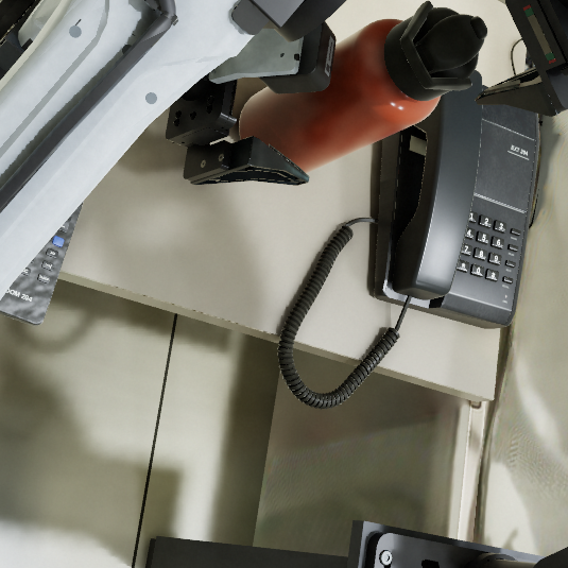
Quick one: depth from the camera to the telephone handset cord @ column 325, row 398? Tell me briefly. It's about 778 millimeters away.
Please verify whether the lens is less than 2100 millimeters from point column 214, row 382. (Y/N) Y
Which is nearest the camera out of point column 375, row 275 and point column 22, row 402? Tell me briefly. Looks like point column 375, row 275.
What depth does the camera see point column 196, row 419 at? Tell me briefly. I'd say 1142 millimeters.
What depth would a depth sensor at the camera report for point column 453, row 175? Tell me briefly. The depth is 802 millimeters.
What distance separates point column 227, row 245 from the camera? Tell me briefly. Close to 760 millimeters.
